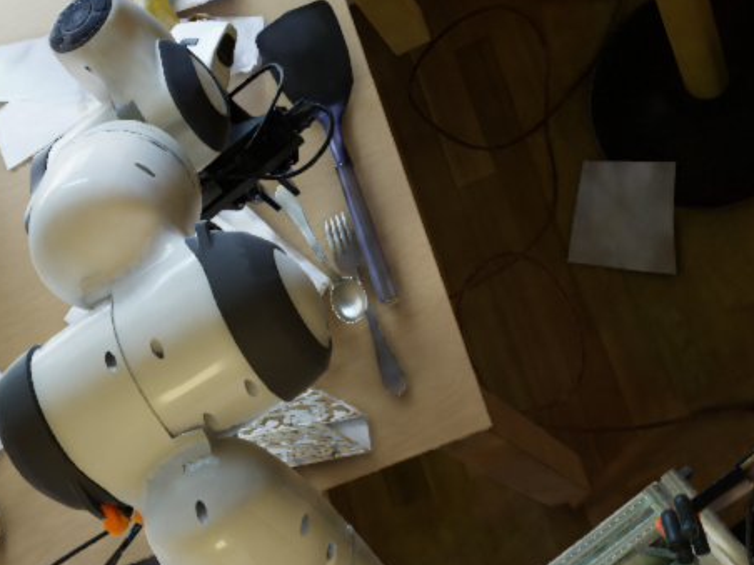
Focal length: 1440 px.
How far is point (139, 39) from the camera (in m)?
1.20
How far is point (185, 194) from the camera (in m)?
0.95
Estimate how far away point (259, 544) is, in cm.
83.6
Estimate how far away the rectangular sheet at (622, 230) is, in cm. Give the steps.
Physical size ~ 15.8 cm
Endpoints: (622, 268), (624, 161)
Size in the image = sqrt((624 - 622)**2 + (268 - 161)**2) = 107 px
Distance from the camera = focal length * physical size / size in the image = 1440 * 15.8 / 107 = 212.6 cm
